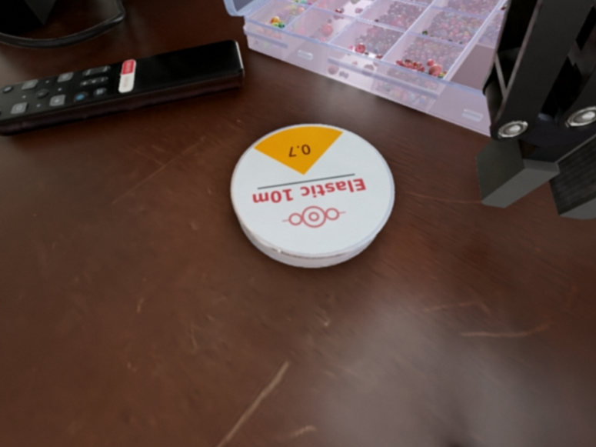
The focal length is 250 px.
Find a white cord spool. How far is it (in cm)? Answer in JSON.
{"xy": [320, 213], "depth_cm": 9.7}
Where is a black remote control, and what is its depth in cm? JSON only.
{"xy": [118, 78], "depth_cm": 15.3}
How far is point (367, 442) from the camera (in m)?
0.07
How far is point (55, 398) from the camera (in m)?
0.09
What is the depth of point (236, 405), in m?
0.08
